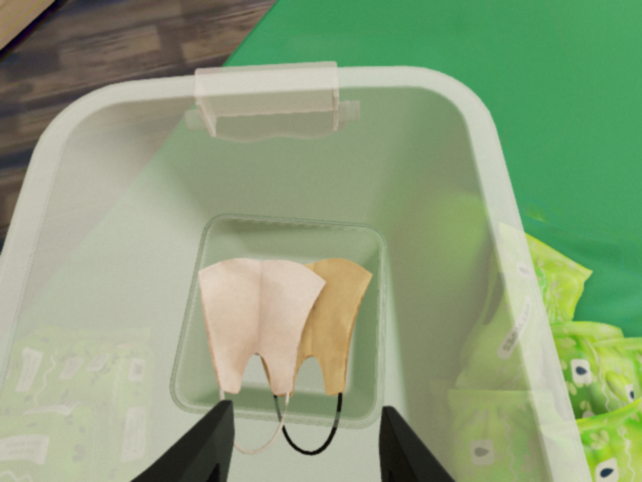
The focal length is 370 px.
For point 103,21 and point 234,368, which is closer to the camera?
point 234,368

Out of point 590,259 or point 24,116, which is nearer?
point 590,259

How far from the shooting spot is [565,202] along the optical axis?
14.81 inches

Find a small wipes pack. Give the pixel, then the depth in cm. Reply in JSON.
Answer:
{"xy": [624, 383], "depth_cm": 27.7}

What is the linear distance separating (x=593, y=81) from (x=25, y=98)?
1.730 metres

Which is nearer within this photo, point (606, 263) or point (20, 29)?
point (606, 263)

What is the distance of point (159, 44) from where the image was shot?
1.463 metres

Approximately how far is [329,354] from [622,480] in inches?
7.69

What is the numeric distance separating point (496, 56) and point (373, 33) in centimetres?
15.0

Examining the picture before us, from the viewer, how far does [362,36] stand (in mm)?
460

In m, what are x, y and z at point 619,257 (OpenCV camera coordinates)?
(0.285, 0.016, 0.355)

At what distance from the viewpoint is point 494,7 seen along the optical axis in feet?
1.560

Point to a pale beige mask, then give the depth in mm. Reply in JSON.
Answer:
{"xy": [271, 330], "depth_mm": 304}

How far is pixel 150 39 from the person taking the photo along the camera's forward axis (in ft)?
4.833

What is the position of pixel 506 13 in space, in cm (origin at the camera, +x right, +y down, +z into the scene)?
(23.5, -28.8, 47.1)

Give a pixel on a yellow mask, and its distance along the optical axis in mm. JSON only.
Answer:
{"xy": [332, 341], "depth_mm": 294}

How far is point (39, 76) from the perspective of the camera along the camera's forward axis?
4.633 ft

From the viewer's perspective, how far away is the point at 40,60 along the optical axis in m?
1.441

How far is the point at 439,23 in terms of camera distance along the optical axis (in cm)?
46.7

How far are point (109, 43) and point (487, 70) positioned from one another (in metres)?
1.568
